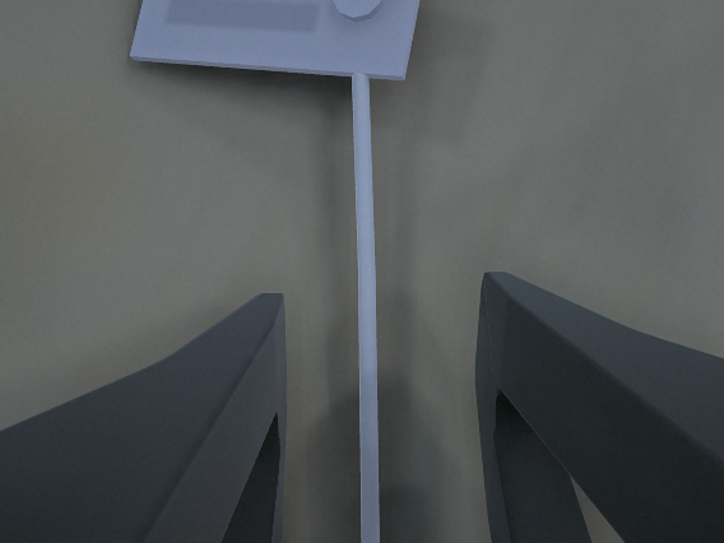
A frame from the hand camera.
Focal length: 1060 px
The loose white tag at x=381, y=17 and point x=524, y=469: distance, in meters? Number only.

0.062

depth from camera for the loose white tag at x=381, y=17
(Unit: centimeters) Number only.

13.4

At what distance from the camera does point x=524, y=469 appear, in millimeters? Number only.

102

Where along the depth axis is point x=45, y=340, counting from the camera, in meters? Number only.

0.131

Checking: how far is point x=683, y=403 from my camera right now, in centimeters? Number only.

6.1

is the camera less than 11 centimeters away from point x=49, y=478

Yes.

